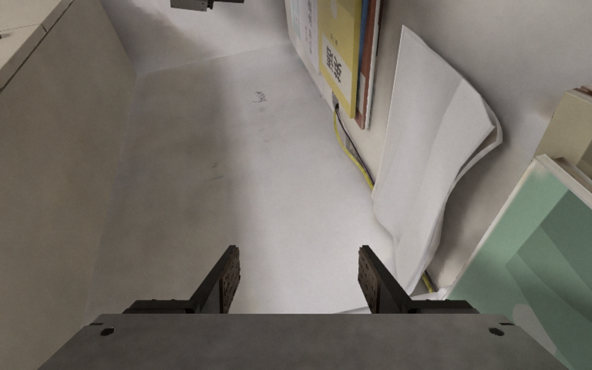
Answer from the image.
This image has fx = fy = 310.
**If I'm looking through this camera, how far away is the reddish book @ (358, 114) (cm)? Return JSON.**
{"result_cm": 56.4}

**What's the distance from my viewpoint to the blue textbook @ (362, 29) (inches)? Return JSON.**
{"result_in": 17.4}

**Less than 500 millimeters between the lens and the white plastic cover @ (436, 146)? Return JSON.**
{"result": true}

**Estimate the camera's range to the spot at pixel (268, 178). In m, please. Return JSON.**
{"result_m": 0.678}

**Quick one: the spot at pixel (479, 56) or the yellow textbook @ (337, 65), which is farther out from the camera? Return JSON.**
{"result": "yellow textbook @ (337, 65)"}

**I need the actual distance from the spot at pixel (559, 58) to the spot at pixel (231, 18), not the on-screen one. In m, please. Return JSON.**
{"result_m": 1.032}

